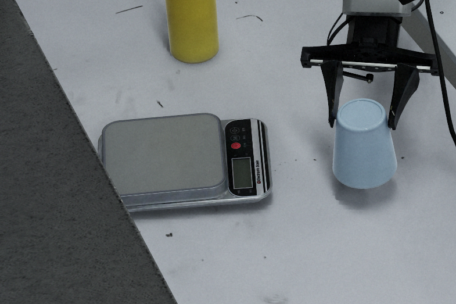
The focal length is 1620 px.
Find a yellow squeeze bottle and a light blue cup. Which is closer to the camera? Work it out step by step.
Yellow squeeze bottle: at (196, 19), depth ≈ 205.1 cm
Light blue cup: at (358, 165), depth ≈ 183.2 cm
Comparison: 183.2 < 205.1
Closer: light blue cup
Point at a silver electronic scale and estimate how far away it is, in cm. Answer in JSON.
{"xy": [157, 164], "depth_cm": 189.3}
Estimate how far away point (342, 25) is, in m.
1.89
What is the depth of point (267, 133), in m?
1.96
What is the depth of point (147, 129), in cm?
194.2
